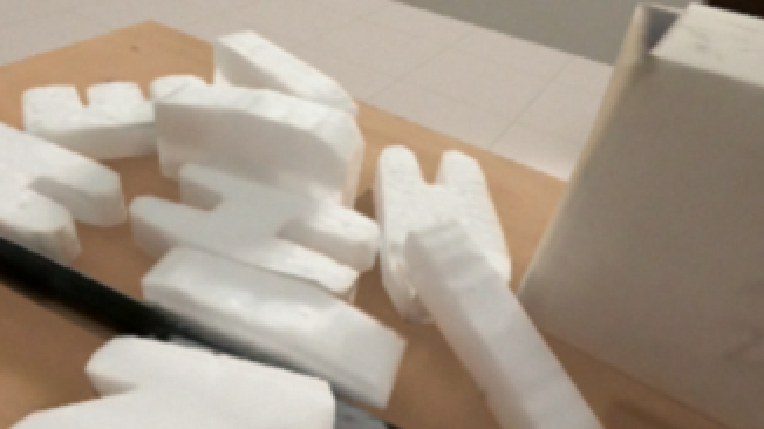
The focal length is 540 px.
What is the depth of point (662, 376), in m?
0.127
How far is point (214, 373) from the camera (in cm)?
9.7
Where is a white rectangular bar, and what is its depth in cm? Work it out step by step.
Pixel: (458, 289)
Opposite edges: (466, 373), (534, 327)
Size in the image = √((534 − 466)² + (373 − 327)²) = 82 px
Real size ≈ 1.8 cm
Depth = focal length × real size ÷ size in the image = 540 × 1.8 ÷ 82 = 11.9 cm
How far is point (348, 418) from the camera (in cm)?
10.8
